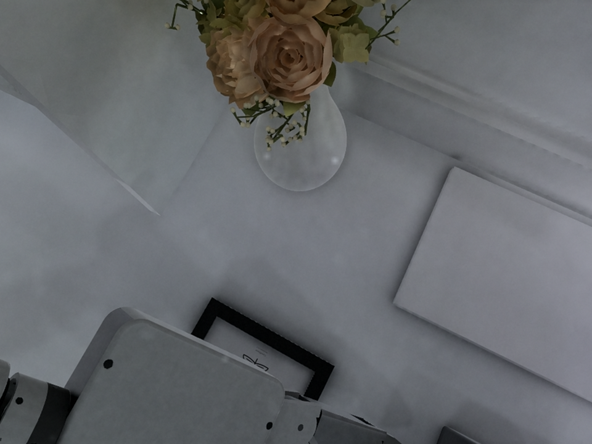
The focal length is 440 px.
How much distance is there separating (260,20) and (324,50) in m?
0.051

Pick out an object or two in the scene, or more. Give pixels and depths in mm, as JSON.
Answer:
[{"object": "white rectangular slab", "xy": [495, 256], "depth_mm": 504}, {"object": "orange flowers", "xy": [286, 32], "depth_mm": 272}]

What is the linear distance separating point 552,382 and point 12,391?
19.67 inches

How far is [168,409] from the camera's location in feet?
0.841

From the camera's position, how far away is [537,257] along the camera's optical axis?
505mm

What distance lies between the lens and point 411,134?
0.544 meters

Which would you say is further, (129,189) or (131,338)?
(129,189)

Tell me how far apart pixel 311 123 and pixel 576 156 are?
0.903ft

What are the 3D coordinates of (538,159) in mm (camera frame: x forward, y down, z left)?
(476, -66, -256)

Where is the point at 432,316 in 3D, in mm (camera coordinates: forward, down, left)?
(486, 103, -148)

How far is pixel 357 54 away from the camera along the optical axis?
28.2 cm

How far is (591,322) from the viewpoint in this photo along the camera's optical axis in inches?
19.20

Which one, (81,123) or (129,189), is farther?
(129,189)

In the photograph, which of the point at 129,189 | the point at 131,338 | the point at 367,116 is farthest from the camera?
the point at 367,116

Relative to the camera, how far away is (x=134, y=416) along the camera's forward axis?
9.67 inches

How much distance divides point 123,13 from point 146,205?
0.764 feet

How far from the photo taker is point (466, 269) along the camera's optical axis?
50.0 centimetres

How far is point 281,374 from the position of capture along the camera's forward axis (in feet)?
1.557
